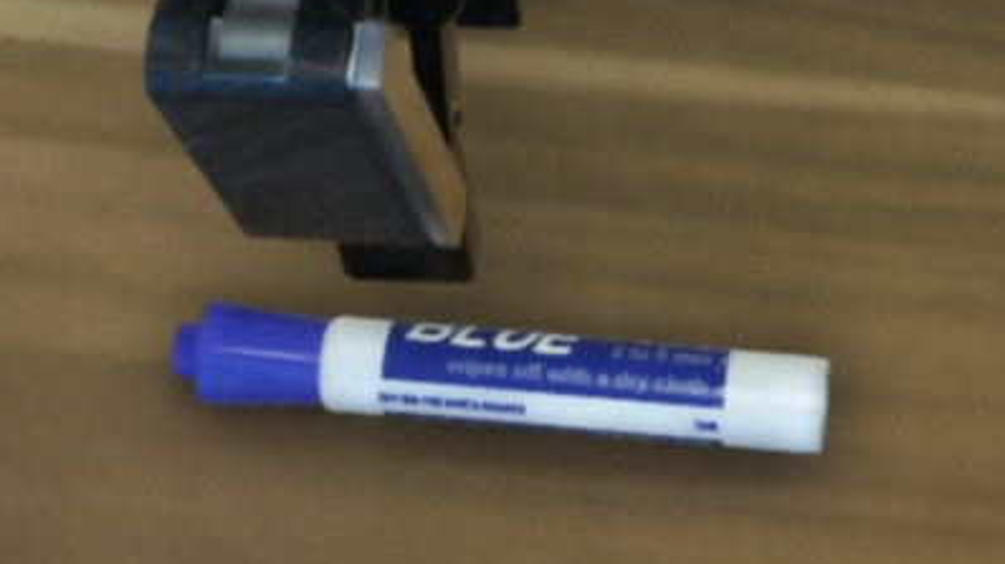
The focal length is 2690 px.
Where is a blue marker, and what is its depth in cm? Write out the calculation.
Position in the image: (512, 375)
Endpoints: (318, 362), (827, 406)
Apparent size = sqrt((827 - 318)^2 + (406 - 362)^2) = 511 px
Actual size: about 9.3 cm
Distance = focal length * actual size / apparent size = 2690 * 9.3 / 511 = 49.0 cm
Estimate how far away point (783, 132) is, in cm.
54.0
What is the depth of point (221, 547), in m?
0.48
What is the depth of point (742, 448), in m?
0.49
